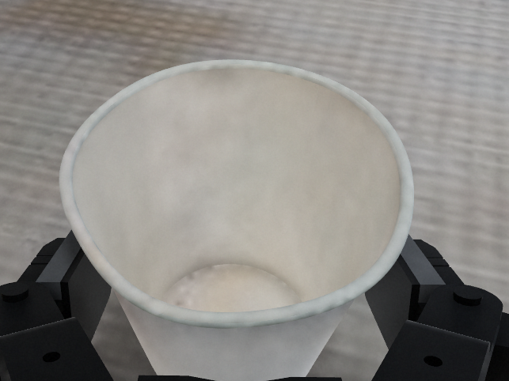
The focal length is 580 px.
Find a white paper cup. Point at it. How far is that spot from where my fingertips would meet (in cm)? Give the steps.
Where the fingertips would meet: at (236, 253), depth ≈ 15.4 cm
White paper cup: at (275, 209), depth ≈ 17.8 cm
Ahead = object depth − fingertip depth = 17.8 − 15.4 = 2.4 cm
Right of the fingertips ≈ 1.3 cm
Down from the fingertips ≈ -1.1 cm
Distance = √(ahead² + right² + down²) = √(2.4² + 1.3² + (-1.1)²) = 2.9 cm
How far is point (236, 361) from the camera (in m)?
0.12
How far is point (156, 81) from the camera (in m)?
0.14
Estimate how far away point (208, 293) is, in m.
0.19
